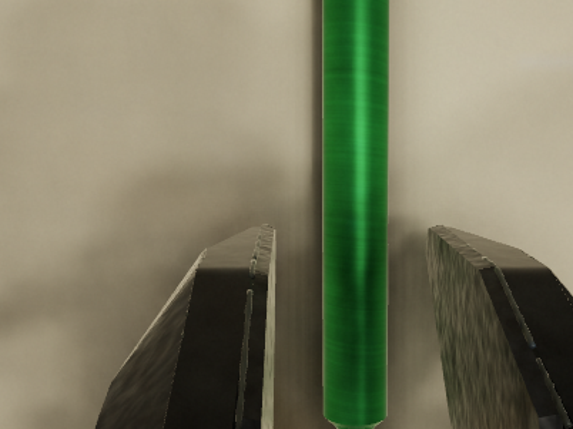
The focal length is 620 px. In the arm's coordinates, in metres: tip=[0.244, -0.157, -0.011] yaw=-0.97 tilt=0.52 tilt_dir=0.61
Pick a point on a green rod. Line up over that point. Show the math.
Green rod: pixel (352, 81)
Spot straight below the gripper: (346, 232)
Gap right in the picture ≈ 0.000 m
Gap up in the picture ≈ 0.027 m
Picture right, in the arm's axes = (cos(yaw), sin(yaw)) = (cos(-0.97), sin(-0.97)) = (0.565, -0.825)
Picture up, in the arm's axes = (-sin(yaw), cos(yaw)) = (0.825, 0.565)
Move = gap right × picture right + gap up × picture up = 0.000 × (0.565, -0.825) + 0.027 × (0.825, 0.565) = (0.022, 0.015) m
Target = tip + move = (0.244, -0.157) + (0.022, 0.015) = (0.266, -0.142) m
Length of the move = √(0.022² + 0.015²) = 0.027 m
Lined up to begin with (within 0.02 m)? 0.027 ≥ 0.02, so no
